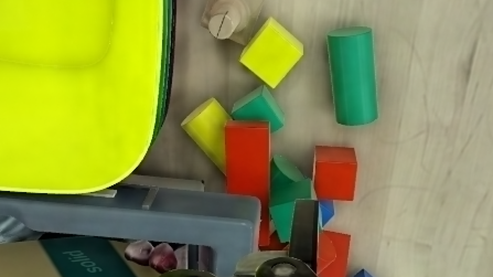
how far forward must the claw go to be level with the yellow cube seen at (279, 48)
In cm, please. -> 21.0
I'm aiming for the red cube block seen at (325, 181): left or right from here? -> left
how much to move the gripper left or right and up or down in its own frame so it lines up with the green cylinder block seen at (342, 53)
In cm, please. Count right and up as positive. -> (-2.1, 1.5)
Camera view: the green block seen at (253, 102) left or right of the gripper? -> left
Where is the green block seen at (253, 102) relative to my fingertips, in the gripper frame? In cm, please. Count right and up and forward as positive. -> (-8.0, -1.7, 21.5)
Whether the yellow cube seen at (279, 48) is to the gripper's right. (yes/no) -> No.
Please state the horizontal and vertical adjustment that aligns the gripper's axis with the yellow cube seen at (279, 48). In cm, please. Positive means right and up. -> (-6.1, 1.9)
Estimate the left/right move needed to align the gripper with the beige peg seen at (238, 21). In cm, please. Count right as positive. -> -8.4
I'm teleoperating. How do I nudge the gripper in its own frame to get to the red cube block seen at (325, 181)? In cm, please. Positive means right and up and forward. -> (-3.1, -7.4, 21.6)
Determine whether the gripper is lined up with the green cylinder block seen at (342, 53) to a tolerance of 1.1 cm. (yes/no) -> No.
